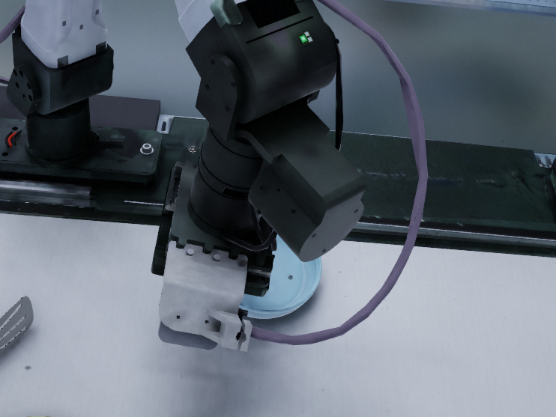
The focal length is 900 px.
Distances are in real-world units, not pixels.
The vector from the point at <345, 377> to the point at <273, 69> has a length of 32.0 cm.
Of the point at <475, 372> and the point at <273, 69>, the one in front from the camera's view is the point at <273, 69>.
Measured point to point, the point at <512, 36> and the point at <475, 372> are 55.6 cm apart.
